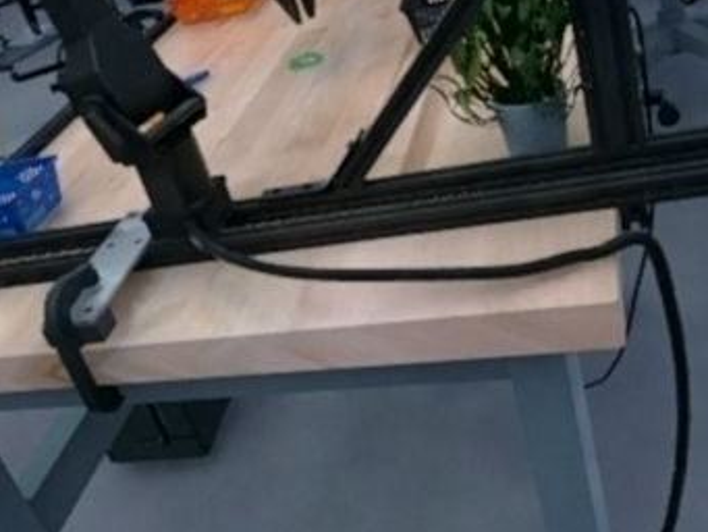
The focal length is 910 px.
From where the picture was taken, the spot at pixel (455, 1) is about 68.7 cm away.
Going straight from the spot at pixel (437, 196) to the orange basket near (183, 1) covers 91.5 cm.
For the orange basket near (183, 1) versus the spot at pixel (30, 267), the deeper object is the orange basket near (183, 1).
Between the spot at pixel (316, 240) and the spot at pixel (424, 354), the lens is nearest to the spot at pixel (424, 354).
